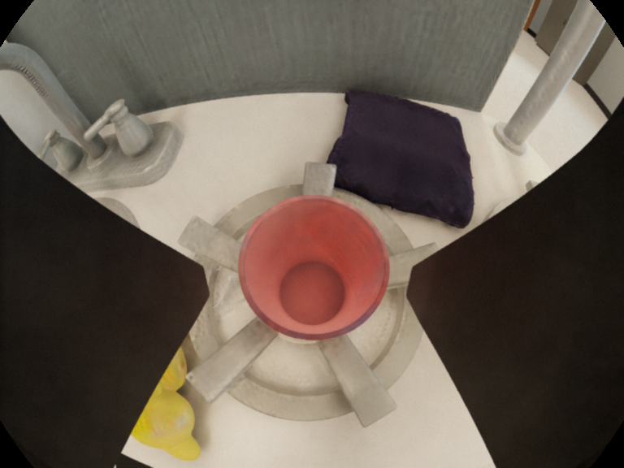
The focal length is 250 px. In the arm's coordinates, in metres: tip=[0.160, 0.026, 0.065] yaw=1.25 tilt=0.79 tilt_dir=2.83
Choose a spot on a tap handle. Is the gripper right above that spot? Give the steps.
Tap handle: pixel (128, 129)
Spot straight below the gripper: (309, 300)
Offset right in the picture ≈ -0.131 m
Offset up in the picture ≈ 0.107 m
Picture right, in the arm's axes = (cos(yaw), sin(yaw)) = (cos(1.25), sin(1.25)) = (0.315, 0.949)
Picture up, in the arm's axes = (-sin(yaw), cos(yaw)) = (-0.949, 0.315)
Move = offset right · picture right + offset up · picture up = -0.131 · (0.315, 0.949) + 0.107 · (-0.949, 0.315) = (-0.143, -0.091) m
Goal = tip + move = (0.160, 0.026) + (-0.143, -0.091) = (0.017, -0.065) m
Distance to move = √((-0.143)² + (-0.091)²) = 0.169 m
Lined up (within 0.02 m)? 0.169 ≥ 0.02, so no
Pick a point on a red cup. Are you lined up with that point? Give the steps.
Red cup: pixel (299, 256)
Spot straight below the gripper: (309, 300)
Offset right in the picture ≈ -0.005 m
Offset up in the picture ≈ 0.018 m
Picture right, in the arm's axes = (cos(yaw), sin(yaw)) = (cos(1.25), sin(1.25)) = (0.315, 0.949)
Picture up, in the arm's axes = (-sin(yaw), cos(yaw)) = (-0.949, 0.315)
Move = offset right · picture right + offset up · picture up = -0.005 · (0.315, 0.949) + 0.018 · (-0.949, 0.315) = (-0.019, 0.001) m
Goal = tip + move = (0.160, 0.026) + (-0.019, 0.001) = (0.141, 0.027) m
Distance to move = √((-0.019)² + 0.001²) = 0.019 m
Lined up (within 0.02 m)? 0.019 < 0.02, so yes
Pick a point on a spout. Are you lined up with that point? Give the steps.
Spout: pixel (80, 125)
Spot straight below the gripper: (309, 300)
Offset right in the picture ≈ -0.179 m
Offset up in the picture ≈ 0.109 m
Picture right, in the arm's axes = (cos(yaw), sin(yaw)) = (cos(1.25), sin(1.25)) = (0.315, 0.949)
Picture up, in the arm's axes = (-sin(yaw), cos(yaw)) = (-0.949, 0.315)
Move = offset right · picture right + offset up · picture up = -0.179 · (0.315, 0.949) + 0.109 · (-0.949, 0.315) = (-0.160, -0.136) m
Goal = tip + move = (0.160, 0.026) + (-0.160, -0.136) = (0.000, -0.110) m
Distance to move = √((-0.160)² + (-0.136)²) = 0.210 m
Lined up (within 0.02 m)? 0.210 ≥ 0.02, so no
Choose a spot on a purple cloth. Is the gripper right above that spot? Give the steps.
Purple cloth: pixel (396, 172)
Spot straight below the gripper: (309, 300)
Offset right in the picture ≈ 0.056 m
Offset up in the picture ≈ 0.081 m
Picture right, in the arm's axes = (cos(yaw), sin(yaw)) = (cos(1.25), sin(1.25)) = (0.315, 0.949)
Picture up, in the arm's axes = (-sin(yaw), cos(yaw)) = (-0.949, 0.315)
Move = offset right · picture right + offset up · picture up = 0.056 · (0.315, 0.949) + 0.081 · (-0.949, 0.315) = (-0.059, 0.079) m
Goal = tip + move = (0.160, 0.026) + (-0.059, 0.079) = (0.101, 0.105) m
Distance to move = √((-0.059)² + 0.079²) = 0.099 m
Lined up (within 0.02 m)? 0.099 ≥ 0.02, so no
